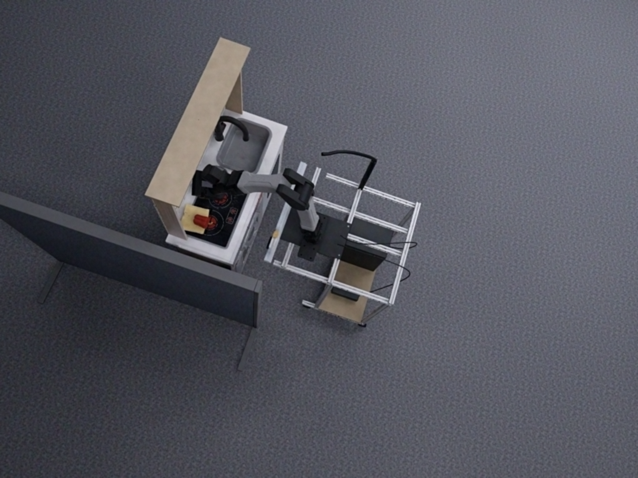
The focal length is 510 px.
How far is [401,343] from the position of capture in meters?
2.62

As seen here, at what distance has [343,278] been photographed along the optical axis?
259.7 centimetres

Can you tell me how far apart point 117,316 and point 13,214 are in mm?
842

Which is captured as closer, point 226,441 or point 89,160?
point 226,441

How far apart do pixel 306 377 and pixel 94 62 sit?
2.12 m

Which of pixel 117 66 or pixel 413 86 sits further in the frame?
pixel 413 86

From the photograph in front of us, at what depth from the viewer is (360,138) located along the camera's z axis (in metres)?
2.96

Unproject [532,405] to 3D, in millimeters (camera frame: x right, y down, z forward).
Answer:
(1096, 855, 2607)

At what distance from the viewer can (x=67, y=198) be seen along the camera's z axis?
2.64 meters

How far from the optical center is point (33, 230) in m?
1.96

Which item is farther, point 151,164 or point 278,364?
point 151,164

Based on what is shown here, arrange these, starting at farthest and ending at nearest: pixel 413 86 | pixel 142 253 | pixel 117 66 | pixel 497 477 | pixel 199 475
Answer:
pixel 413 86
pixel 117 66
pixel 497 477
pixel 199 475
pixel 142 253

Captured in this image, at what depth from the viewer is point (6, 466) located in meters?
2.24

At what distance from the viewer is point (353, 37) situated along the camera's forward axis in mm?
3169

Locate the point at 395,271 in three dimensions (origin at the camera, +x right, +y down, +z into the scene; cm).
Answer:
(40.9, 17.3, 273.6)

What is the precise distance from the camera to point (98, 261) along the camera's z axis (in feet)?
7.08

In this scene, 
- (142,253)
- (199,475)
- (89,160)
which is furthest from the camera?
(89,160)

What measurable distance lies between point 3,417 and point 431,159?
253.4 cm

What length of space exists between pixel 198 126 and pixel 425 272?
1.56m

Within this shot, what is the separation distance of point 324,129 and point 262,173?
942 millimetres

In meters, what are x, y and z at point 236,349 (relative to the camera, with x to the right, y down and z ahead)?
(-0.408, 0.546, 2.511)

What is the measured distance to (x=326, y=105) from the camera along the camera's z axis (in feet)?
9.83

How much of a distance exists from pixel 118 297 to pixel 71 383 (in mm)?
446
